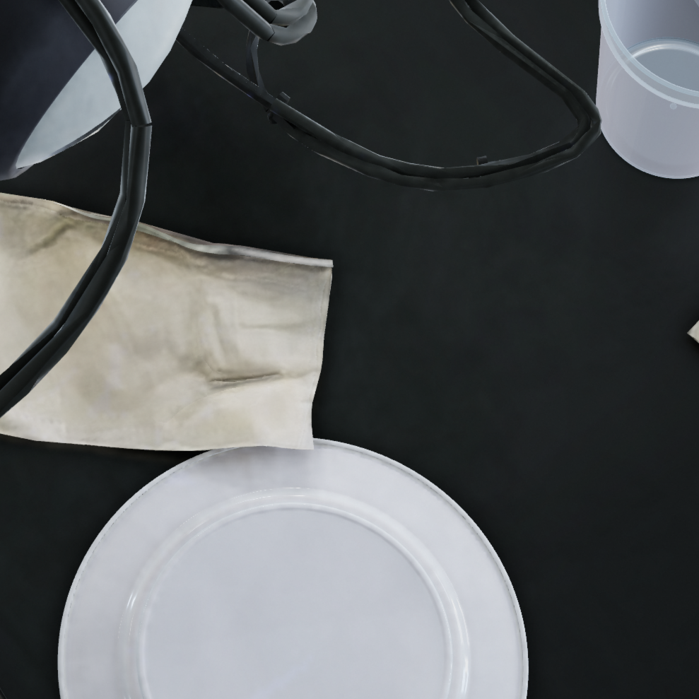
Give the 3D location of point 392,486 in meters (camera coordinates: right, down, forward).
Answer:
(0.018, 0.057, 1.456)

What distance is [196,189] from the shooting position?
1.503 meters

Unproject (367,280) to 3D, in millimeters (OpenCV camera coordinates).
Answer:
(8, -29, 1494)

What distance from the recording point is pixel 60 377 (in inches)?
57.79

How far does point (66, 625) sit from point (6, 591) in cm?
2.9

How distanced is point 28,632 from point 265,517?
10.7 centimetres

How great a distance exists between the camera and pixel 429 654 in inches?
56.06

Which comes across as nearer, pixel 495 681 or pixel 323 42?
pixel 495 681

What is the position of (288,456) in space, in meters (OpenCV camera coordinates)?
(-0.025, 0.044, 1.459)

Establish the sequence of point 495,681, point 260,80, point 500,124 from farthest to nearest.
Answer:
point 500,124
point 495,681
point 260,80

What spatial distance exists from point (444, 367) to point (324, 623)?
0.419 ft

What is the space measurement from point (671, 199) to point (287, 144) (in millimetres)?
166

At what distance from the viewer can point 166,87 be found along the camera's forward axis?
59.82 inches

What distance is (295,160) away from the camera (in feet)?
4.957

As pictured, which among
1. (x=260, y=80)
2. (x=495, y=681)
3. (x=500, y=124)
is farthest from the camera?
(x=500, y=124)

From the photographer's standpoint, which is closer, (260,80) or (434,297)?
(260,80)

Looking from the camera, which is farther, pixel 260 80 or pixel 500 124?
pixel 500 124

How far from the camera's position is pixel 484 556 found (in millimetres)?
1450

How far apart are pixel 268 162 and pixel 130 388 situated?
0.391 feet

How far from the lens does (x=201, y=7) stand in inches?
60.39

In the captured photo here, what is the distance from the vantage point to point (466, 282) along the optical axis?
1.496 metres

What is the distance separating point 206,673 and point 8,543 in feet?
0.330

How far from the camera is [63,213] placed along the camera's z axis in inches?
58.43
